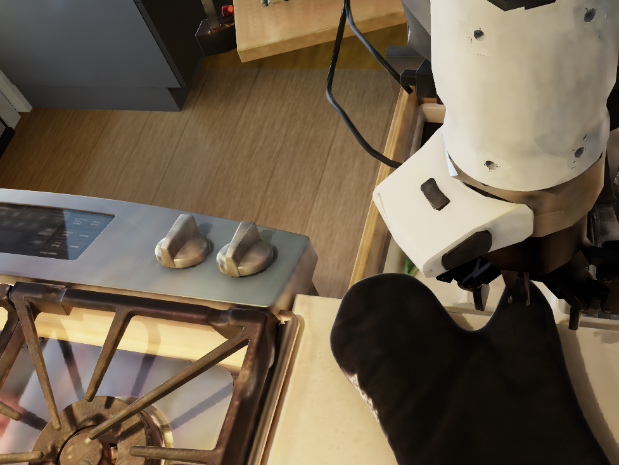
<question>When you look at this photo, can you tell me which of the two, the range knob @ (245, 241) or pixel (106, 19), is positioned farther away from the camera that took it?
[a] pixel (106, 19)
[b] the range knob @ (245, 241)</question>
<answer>a</answer>
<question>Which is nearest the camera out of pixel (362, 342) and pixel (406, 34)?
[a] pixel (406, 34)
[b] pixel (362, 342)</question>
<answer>b</answer>
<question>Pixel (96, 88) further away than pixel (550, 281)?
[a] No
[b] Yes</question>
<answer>b</answer>
